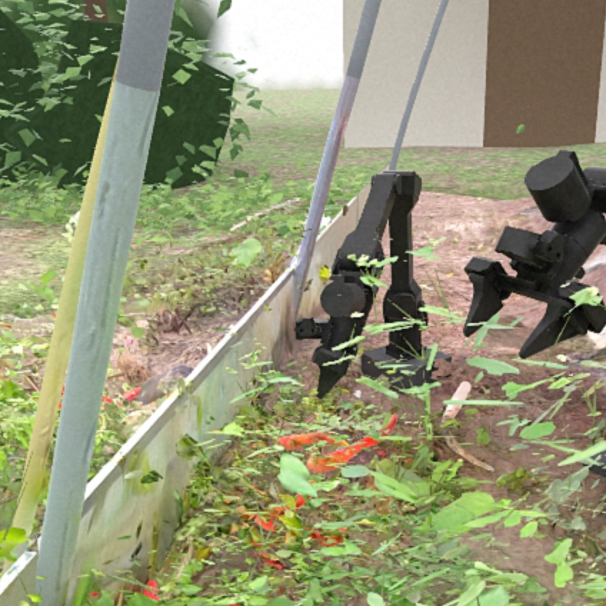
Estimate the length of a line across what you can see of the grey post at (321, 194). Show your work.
Physical size: about 49.6 cm
Endpoints: (293, 303), (352, 77)
Size in the image = sqrt((352 - 293)^2 + (303 - 77)^2) = 234 px
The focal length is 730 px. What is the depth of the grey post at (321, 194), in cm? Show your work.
Distance = focal length * physical size / size in the image = 730 * 49.6 / 234 = 154.7 cm
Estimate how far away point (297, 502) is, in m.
1.07
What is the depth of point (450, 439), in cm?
130.2
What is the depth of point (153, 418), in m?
0.94
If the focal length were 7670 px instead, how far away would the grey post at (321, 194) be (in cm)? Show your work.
Distance = focal length * physical size / size in the image = 7670 * 49.6 / 234 = 1625.8 cm
